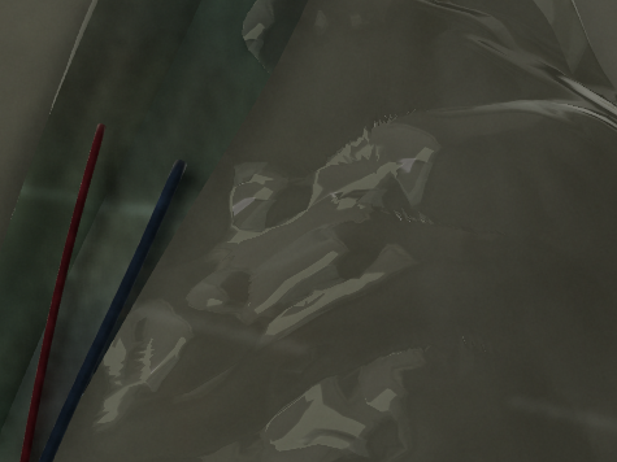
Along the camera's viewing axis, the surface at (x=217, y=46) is 57 cm out.
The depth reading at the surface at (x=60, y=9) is 61 cm.
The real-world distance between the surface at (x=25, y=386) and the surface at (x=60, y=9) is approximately 10 cm.
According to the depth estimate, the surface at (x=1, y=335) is 54 cm from the camera.
